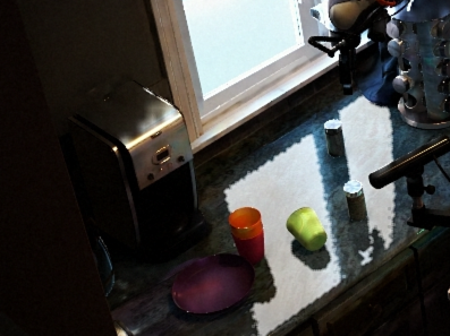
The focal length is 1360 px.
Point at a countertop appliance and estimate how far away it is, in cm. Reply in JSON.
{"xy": [135, 165], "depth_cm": 306.3}
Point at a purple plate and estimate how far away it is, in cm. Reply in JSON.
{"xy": [206, 284], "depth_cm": 313.8}
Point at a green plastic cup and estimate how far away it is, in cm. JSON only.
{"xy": [314, 235], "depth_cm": 315.0}
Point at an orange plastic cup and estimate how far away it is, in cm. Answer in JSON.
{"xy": [246, 216], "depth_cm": 317.8}
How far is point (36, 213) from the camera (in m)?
2.038
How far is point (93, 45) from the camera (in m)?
3.179
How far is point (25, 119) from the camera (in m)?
1.961
